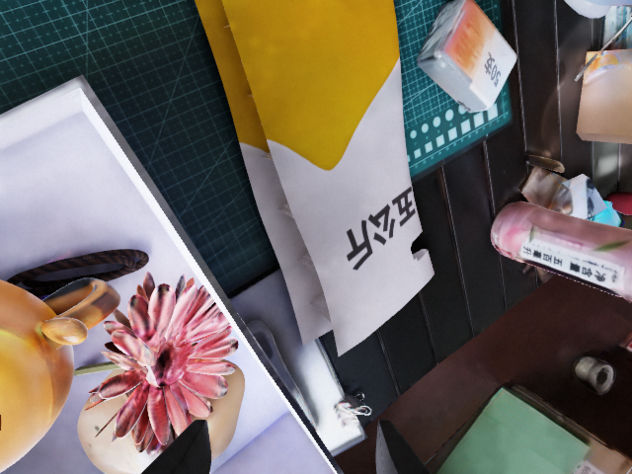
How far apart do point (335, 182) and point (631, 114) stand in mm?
343

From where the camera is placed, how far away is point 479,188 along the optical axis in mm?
428

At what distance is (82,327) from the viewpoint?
0.19 meters

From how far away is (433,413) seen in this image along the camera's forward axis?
1.32m

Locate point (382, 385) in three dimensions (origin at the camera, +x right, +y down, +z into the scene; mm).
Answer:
(70, 157, 442)

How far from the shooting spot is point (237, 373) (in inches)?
12.36

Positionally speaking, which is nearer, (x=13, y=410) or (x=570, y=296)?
(x=13, y=410)

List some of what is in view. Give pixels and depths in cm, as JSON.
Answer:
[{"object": "white orange box", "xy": [455, 45], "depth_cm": 32.0}, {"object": "gerbera flower", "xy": [165, 404], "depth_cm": 23.5}, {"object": "pink bottle", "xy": [533, 233], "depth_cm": 40.9}]

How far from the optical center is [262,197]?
300 mm

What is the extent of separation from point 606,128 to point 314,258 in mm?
379

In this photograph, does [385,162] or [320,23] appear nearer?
[320,23]

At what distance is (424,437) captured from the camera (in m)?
1.34

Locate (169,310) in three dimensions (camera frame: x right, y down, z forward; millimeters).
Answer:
(-82, 41, 234)

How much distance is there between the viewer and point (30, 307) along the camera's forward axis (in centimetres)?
20.0

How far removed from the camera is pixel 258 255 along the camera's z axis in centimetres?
32.1

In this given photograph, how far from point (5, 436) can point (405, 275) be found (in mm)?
286

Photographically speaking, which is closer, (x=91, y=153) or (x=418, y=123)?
(x=91, y=153)

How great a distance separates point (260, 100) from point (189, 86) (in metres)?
0.05
